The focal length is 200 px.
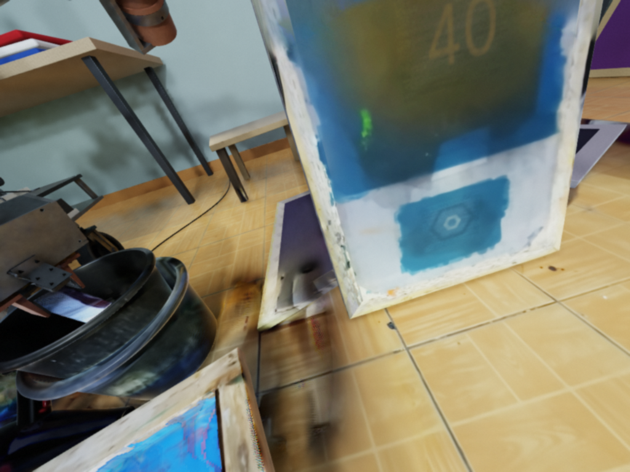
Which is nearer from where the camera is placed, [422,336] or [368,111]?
[368,111]

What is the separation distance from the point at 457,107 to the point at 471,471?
1.743 ft

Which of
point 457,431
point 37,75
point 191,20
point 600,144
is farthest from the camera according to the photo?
point 191,20

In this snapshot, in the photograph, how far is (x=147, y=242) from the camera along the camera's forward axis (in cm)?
105.8

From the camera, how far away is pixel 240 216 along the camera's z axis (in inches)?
40.43

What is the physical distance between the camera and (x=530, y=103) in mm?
344

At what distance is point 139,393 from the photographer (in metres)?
0.398

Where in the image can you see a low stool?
(219, 146)

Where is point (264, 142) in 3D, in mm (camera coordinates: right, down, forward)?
(-456, -843, 1811)

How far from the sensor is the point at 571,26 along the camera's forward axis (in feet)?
1.021

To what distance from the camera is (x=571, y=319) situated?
36.8 cm

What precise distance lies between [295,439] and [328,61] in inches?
23.43

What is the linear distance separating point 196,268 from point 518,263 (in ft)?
3.215

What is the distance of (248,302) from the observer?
586 millimetres

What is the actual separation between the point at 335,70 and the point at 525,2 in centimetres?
29.3

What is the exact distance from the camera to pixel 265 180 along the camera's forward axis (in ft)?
4.381

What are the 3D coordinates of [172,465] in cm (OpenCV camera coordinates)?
(-19.0, 30.7, 26.9)

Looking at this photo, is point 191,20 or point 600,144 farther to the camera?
point 191,20
